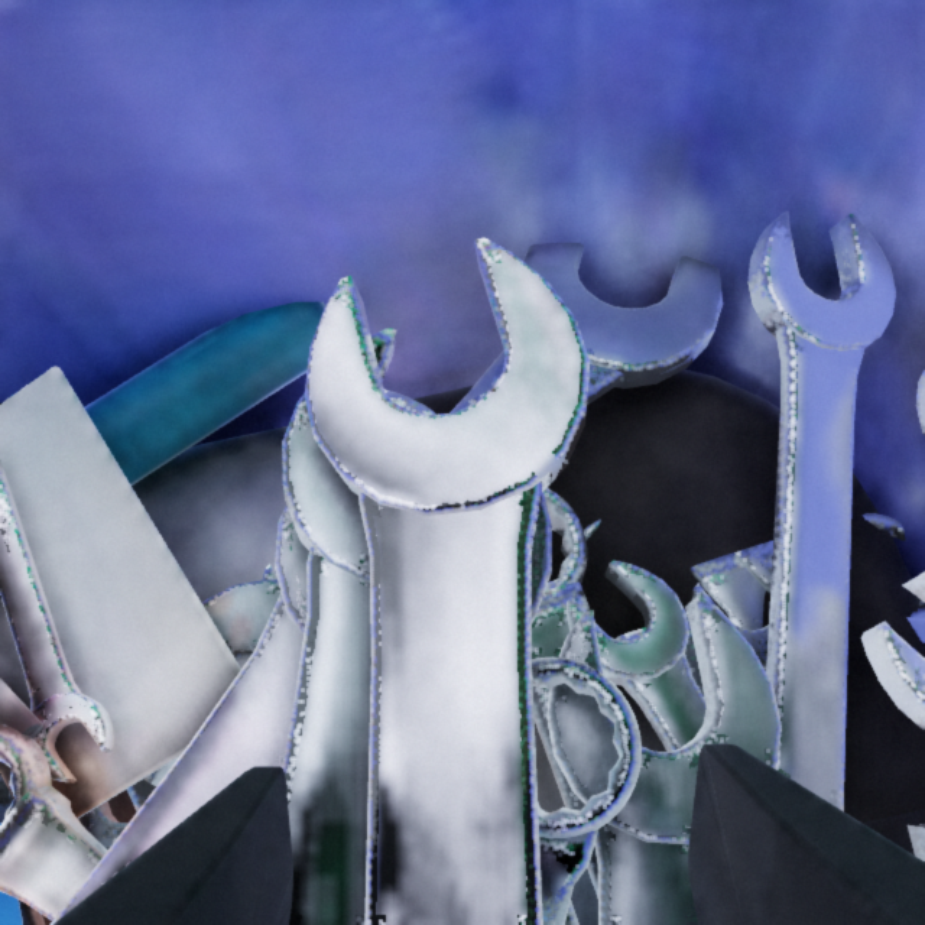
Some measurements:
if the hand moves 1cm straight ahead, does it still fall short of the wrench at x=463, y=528 Yes.
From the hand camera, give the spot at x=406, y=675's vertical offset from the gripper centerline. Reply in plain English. On the wrist cam picture, the spot at x=406, y=675 is away from where the fingers aim, vertically, by 0.6cm up.
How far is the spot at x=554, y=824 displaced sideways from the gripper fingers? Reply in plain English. The lateral offset of the spot at x=554, y=824 from the gripper fingertips is 0.7cm to the right.
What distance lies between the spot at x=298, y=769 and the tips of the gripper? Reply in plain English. Measured at the fingertips, my distance to the spot at x=298, y=769 is 2.5cm.
